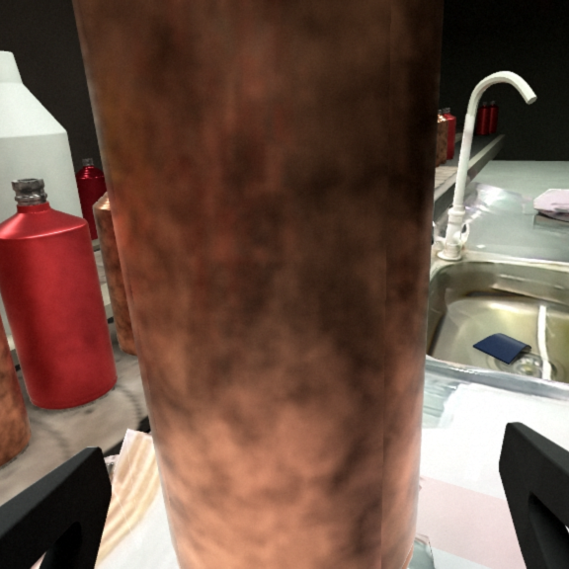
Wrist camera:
Between point [245, 154] and point [6, 265], the end-of-arm tool is nearest to point [245, 154].
From the end effector fingertips to the red bottle at [25, 244] it is 37.9 centimeters.
The lateral offset of point [80, 396] from the gripper fingertips is 20.5 centimeters to the left.
The remaining forward travel before the fingers are even with point [80, 396] is 28.8 centimeters.
